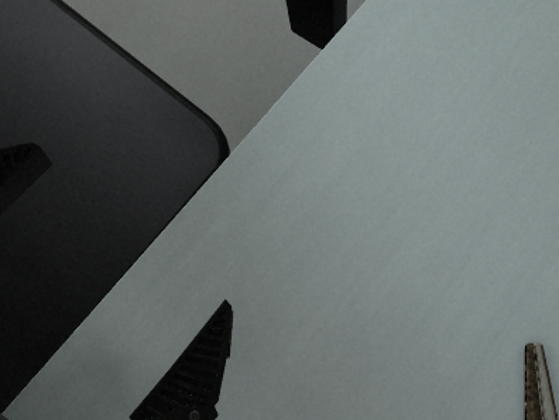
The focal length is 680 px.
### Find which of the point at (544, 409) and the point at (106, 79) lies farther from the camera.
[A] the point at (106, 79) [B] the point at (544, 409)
[A] the point at (106, 79)

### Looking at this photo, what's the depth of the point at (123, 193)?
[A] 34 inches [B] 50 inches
[A] 34 inches

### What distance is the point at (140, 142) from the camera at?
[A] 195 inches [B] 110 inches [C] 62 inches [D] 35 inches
[D] 35 inches

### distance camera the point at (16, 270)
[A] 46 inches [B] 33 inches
[B] 33 inches

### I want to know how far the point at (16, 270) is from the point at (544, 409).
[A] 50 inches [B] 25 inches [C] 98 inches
[B] 25 inches

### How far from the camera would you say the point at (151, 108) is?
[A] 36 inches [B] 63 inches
[A] 36 inches

